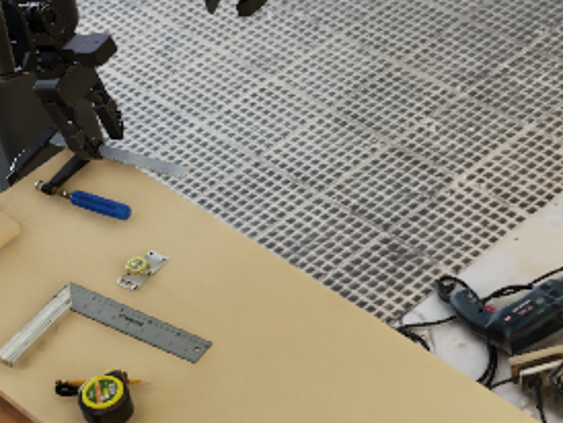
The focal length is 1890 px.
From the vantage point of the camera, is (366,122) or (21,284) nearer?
(21,284)

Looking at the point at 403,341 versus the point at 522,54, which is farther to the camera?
the point at 522,54

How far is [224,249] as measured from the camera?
2.692 meters

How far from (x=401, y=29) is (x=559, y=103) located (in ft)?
1.683

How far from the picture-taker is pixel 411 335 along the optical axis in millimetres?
3549

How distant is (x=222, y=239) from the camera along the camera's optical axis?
2708 millimetres

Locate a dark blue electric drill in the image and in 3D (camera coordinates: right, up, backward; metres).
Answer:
[551,317], at (0.501, -0.196, -3.501)

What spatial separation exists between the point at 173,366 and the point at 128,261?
214 mm

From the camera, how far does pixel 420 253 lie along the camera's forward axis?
3775 mm

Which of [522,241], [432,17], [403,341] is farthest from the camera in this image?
[432,17]

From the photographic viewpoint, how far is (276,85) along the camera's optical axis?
14.225ft

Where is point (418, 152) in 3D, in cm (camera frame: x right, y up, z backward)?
(29.2, 12.5, -402.6)

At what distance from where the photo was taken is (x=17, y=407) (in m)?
2.561

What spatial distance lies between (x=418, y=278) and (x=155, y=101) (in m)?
0.953

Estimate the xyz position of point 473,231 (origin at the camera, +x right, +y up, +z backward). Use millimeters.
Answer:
(386, -39, -3792)

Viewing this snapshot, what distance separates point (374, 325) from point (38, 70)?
0.657 m

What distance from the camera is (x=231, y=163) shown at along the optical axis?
163.02 inches

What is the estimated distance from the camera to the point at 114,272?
2.700 metres

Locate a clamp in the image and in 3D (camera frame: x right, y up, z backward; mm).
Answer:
(66, 171), at (-323, 61, -2853)
